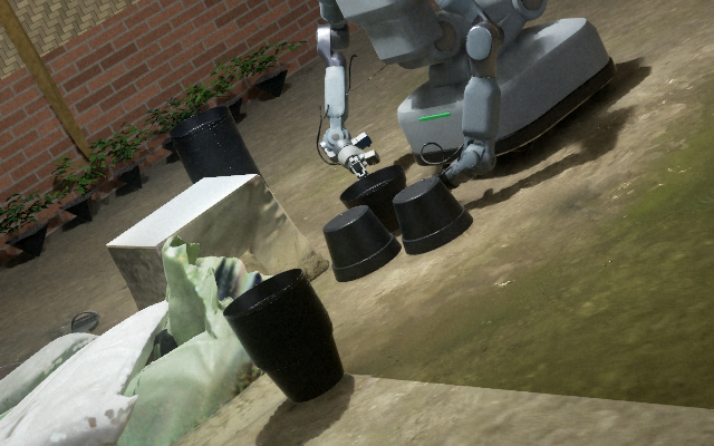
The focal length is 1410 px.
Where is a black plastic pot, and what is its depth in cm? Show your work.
Pixel: (354, 249)
Opposite edges: (330, 256), (385, 228)
Apparent size = √((385 − 330)² + (256 − 228)²) = 62 px
Real size ≈ 18.5 cm
Depth = focal length × real size ÷ apparent size = 1410 × 18.5 ÷ 62 = 420.7 cm
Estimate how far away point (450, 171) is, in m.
4.223
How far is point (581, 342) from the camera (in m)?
3.010
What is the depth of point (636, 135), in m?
4.057
